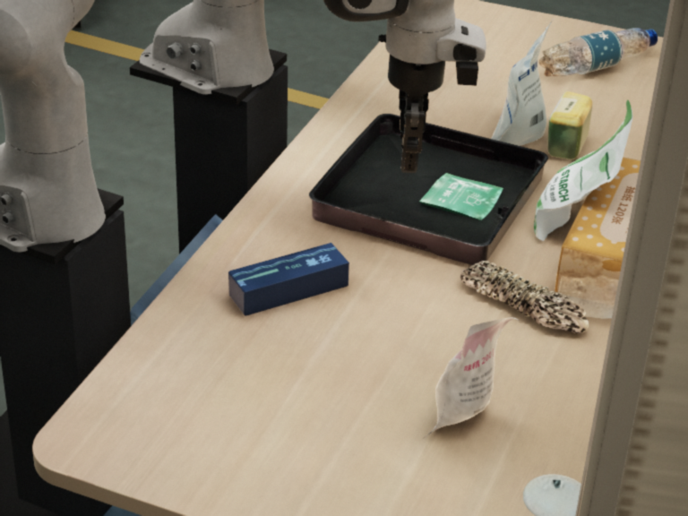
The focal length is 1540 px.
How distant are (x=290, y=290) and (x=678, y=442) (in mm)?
765

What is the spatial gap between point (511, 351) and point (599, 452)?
23.10 inches

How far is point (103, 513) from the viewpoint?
2429 millimetres

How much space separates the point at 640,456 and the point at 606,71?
1.32 meters

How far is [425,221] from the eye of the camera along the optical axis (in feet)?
7.22

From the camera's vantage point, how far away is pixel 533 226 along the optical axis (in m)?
2.21

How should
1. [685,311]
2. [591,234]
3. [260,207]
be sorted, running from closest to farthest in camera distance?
[685,311], [591,234], [260,207]

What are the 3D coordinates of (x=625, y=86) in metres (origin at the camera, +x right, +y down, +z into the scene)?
(0.468, -0.285, 2.552)

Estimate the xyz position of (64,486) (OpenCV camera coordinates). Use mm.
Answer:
(-324, 265, 1778)

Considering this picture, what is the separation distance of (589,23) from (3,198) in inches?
45.48

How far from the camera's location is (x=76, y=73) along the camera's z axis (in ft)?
6.73

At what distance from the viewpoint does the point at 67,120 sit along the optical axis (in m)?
2.04

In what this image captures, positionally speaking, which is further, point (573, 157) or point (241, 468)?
point (573, 157)

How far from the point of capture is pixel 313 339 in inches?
77.94

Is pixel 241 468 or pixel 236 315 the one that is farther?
pixel 236 315

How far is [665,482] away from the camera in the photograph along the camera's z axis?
4.586ft

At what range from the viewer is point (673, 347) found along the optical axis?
1.31 metres
